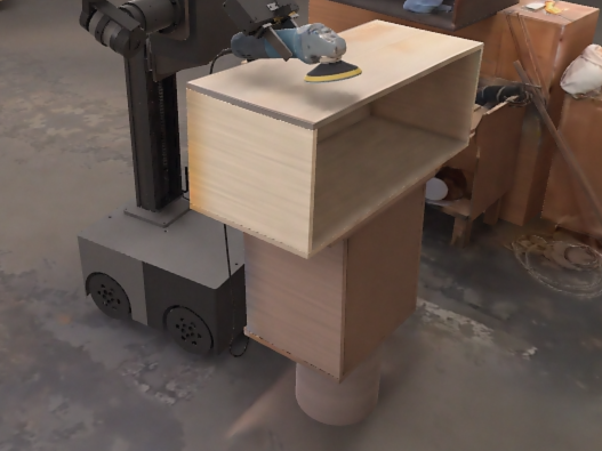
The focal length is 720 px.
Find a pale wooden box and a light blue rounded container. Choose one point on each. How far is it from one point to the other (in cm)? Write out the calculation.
Pale wooden box: pixel (385, 125), depth ≈ 219.5 cm
Light blue rounded container: pixel (433, 3), depth ≈ 281.3 cm
Offset across the image ≈ 57.2 cm
Depth offset = 281.3 - 219.5 = 61.8 cm
Total distance = sqrt(offset across the image^2 + depth offset^2) = sqrt(57.2^2 + 61.8^2) = 84.2 cm
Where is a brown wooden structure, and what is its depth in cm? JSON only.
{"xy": [489, 176], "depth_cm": 286.6}
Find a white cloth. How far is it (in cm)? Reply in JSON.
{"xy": [576, 79], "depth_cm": 279.3}
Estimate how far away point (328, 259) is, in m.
1.761
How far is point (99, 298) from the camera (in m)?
2.491
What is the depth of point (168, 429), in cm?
211.8
